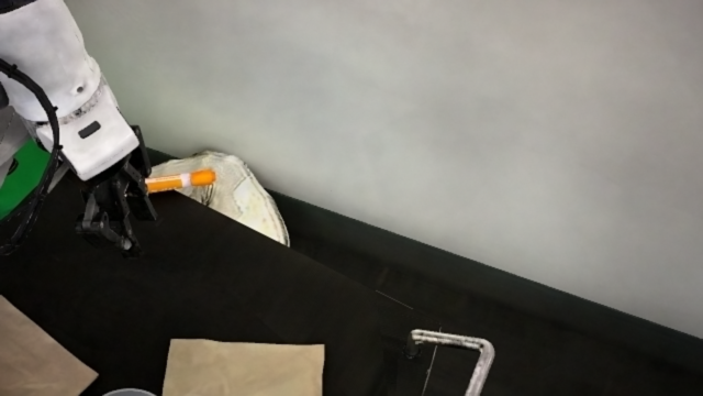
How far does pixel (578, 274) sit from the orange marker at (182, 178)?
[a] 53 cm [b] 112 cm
[b]
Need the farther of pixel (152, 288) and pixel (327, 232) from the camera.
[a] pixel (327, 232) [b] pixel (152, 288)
[a]
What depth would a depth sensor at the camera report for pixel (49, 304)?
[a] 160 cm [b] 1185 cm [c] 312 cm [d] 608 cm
[a]
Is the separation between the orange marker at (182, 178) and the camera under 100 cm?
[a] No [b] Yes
[a]
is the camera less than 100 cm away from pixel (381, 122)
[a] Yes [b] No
[b]
